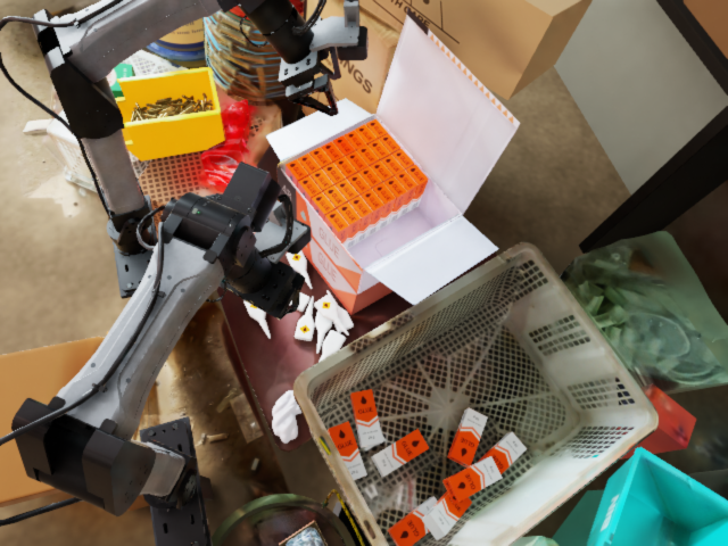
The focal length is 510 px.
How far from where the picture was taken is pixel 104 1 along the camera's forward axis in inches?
23.07

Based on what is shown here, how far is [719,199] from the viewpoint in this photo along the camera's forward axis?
1.274m

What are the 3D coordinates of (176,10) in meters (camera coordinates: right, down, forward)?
(-0.217, -0.305, 0.594)

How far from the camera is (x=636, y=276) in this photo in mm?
1025

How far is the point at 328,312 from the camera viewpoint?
0.962 m

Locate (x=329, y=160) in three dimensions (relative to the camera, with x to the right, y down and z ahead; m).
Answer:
(-0.060, -0.193, 0.881)

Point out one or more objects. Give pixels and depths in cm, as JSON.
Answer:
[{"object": "white cardboard container", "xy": [437, 132], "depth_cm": 83.1}]

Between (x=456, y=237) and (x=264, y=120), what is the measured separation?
0.682m

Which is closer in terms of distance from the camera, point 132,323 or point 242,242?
point 132,323

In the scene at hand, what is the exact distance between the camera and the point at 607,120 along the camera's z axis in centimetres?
156.4

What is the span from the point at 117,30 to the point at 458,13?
0.473 meters

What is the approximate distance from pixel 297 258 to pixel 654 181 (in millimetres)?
811

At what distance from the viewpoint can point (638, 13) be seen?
1372 millimetres

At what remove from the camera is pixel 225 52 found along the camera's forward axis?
1.165 metres

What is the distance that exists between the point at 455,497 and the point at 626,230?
2.961 ft

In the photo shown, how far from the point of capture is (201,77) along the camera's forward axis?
1191 millimetres

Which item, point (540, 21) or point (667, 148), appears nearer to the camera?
point (540, 21)

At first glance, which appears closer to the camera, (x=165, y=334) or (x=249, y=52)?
(x=165, y=334)
